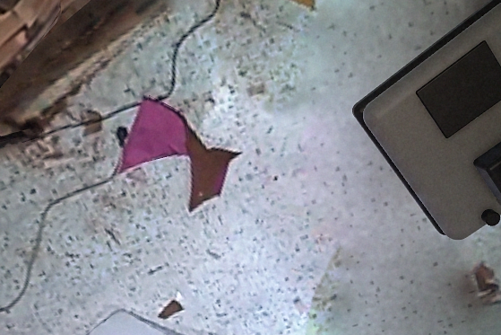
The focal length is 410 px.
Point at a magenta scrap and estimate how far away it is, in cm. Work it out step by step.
Location: (162, 133)
Endpoints: (136, 131), (190, 150)
Span in the image = sqrt((190 - 136)^2 + (150 - 131)^2) = 57 px
Actual span: about 17.0 cm
Distance from the camera = focal length * actual span / span in the image = 410 * 17.0 / 57 = 122.3 cm
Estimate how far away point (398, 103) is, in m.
1.030
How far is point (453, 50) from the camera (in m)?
1.004
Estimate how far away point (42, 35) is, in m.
0.631
